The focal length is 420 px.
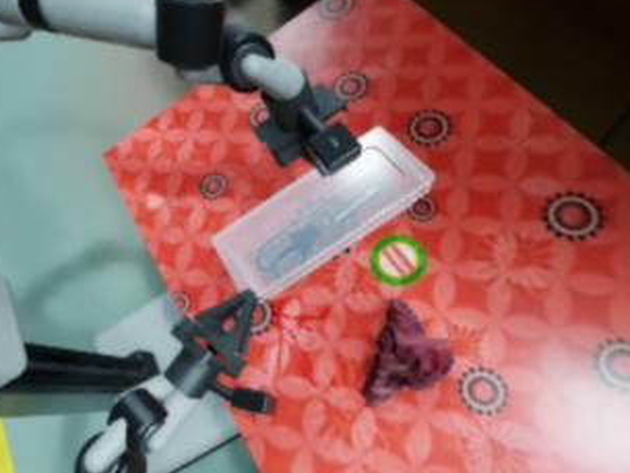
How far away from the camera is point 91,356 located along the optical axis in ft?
2.892

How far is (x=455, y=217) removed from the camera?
628 mm

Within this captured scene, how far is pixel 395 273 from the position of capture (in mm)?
611

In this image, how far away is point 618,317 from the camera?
562mm

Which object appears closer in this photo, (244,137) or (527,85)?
(244,137)

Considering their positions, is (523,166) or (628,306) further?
(523,166)

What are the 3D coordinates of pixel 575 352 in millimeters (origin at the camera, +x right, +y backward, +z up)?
(299, -553, -138)

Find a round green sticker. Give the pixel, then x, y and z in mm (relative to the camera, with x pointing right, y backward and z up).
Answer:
[399,255], at (112, -619, -27)

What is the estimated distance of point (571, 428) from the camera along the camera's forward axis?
52.6cm

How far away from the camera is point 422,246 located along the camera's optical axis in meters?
0.619

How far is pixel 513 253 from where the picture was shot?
60.2 centimetres

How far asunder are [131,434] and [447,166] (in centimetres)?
54.8

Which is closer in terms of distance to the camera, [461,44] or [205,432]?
[461,44]

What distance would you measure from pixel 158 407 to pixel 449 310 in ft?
1.262

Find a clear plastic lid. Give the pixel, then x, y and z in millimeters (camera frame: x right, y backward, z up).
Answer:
(383, 160), at (84, -588, 101)

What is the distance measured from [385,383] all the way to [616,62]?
72.5cm

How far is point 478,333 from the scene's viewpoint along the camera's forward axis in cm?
57.2

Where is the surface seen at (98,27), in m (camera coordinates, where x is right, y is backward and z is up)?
(-0.209, -0.377, 0.199)

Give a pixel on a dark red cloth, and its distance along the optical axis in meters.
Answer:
[403, 341], 0.526 meters

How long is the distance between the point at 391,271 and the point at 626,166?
26.35 inches
